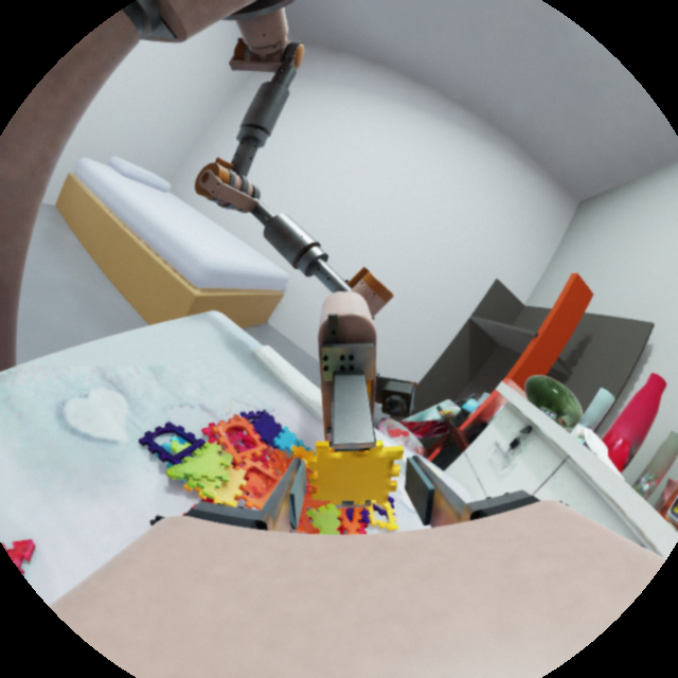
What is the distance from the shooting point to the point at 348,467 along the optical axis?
0.449 ft

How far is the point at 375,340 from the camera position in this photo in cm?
20.5

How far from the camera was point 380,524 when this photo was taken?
0.906 feet

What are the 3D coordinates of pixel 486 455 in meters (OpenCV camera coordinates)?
(0.371, 0.291, 0.571)

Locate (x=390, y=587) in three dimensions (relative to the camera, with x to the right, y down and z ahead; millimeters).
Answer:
(10, 49, 37)

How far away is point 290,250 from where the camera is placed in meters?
0.415

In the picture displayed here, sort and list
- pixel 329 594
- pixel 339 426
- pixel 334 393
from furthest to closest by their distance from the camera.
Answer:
pixel 334 393 > pixel 339 426 > pixel 329 594

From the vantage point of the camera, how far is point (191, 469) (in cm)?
18.4

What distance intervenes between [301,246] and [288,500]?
37.6 centimetres

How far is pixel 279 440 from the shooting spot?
0.306 meters

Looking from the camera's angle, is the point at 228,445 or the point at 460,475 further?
the point at 460,475

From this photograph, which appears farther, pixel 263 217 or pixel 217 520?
pixel 263 217

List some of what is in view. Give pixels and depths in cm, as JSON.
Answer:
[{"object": "yellow square", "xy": [337, 486], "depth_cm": 14.2}, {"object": "lime triangle", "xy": [213, 470], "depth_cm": 19.8}]

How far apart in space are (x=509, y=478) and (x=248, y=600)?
0.618 meters

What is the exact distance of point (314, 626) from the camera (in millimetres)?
27

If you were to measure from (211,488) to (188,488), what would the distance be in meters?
0.020

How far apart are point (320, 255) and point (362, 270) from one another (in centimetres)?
7.1

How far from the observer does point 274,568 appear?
0.142 feet
